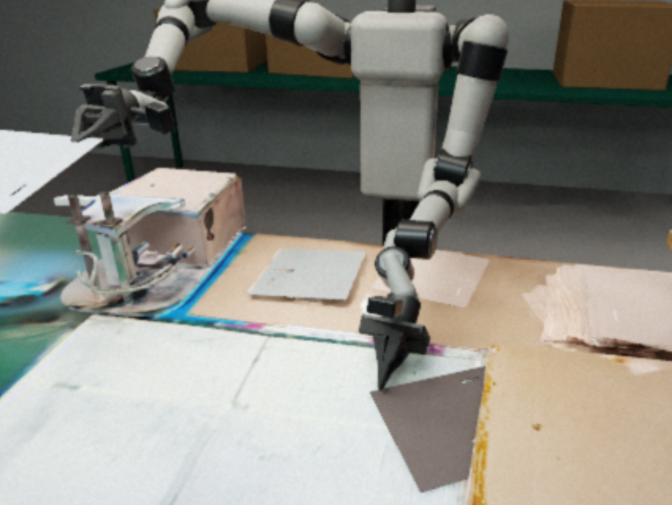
Distance from the surface at (x=70, y=345) to the surface at (x=32, y=361) (cm)? No need to be exact. Digits only.
6
I want to know how far the surface at (x=375, y=35) is from the camera. I need it in cm. No need to be exact. Digits only.
119
Is the surface at (x=188, y=459) further back in the scene than the surface at (x=394, y=106)?
nope
From this vantage point, how far off is the surface at (x=32, y=361) (cm)? No need to be exact. Digits only.
98
